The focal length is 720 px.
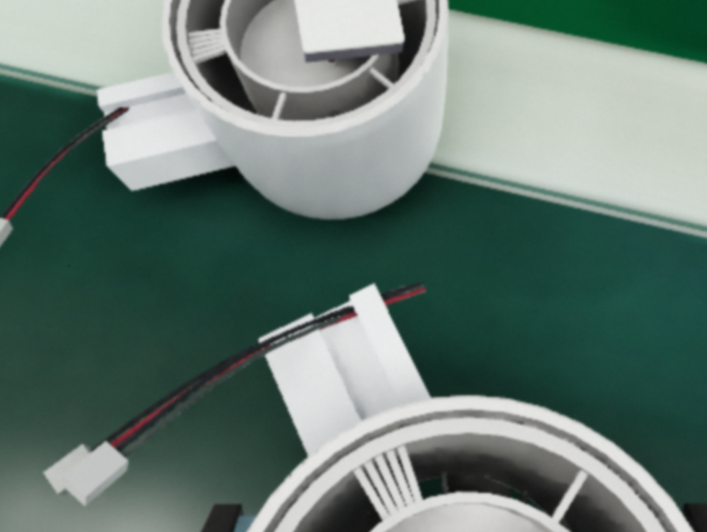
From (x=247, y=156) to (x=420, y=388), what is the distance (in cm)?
7.3

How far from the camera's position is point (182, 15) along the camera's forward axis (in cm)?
16.1

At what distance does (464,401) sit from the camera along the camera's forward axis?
3.60 inches

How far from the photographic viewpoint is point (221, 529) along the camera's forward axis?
106mm

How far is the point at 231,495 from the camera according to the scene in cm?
17.7

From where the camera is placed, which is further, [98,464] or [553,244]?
[553,244]

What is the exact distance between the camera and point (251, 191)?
0.203 m

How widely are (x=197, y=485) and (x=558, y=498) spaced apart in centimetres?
9.1

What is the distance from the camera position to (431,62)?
148 millimetres

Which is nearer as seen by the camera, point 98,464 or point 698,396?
point 98,464

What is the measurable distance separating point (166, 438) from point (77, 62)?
116mm

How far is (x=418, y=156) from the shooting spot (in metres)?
0.177

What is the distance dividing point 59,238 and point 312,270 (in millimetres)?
70

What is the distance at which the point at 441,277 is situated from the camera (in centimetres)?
18.9

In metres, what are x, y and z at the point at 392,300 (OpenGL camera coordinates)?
(0.007, -0.006, -0.127)

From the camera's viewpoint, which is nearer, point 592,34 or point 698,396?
point 698,396

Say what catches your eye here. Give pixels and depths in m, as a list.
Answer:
- white rail [642,121]: 0.197 m

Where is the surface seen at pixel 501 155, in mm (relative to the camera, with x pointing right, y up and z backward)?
(42, 31, -198)
